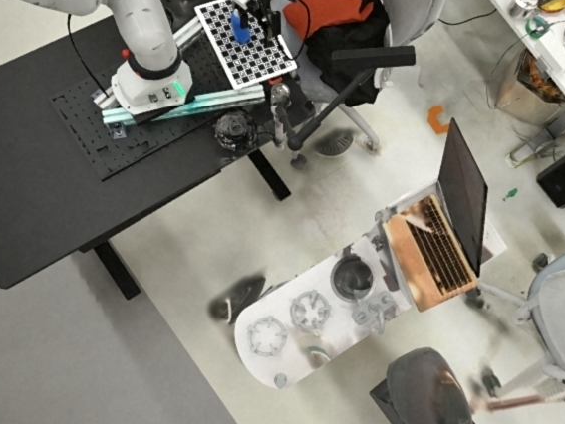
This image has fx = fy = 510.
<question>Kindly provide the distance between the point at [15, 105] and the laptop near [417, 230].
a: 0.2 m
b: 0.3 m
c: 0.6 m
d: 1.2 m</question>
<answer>d</answer>
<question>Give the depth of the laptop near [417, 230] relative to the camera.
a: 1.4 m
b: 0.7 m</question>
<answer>a</answer>
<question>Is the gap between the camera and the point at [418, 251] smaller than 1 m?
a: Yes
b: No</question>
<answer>b</answer>
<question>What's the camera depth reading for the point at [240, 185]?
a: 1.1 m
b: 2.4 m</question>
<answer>b</answer>
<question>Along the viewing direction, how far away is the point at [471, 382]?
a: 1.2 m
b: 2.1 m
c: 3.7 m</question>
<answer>b</answer>
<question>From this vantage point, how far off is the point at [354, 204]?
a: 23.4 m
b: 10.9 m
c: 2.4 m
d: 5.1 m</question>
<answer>c</answer>
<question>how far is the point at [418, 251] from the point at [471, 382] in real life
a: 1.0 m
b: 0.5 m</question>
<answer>a</answer>
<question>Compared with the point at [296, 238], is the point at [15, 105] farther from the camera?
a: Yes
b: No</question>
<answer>b</answer>
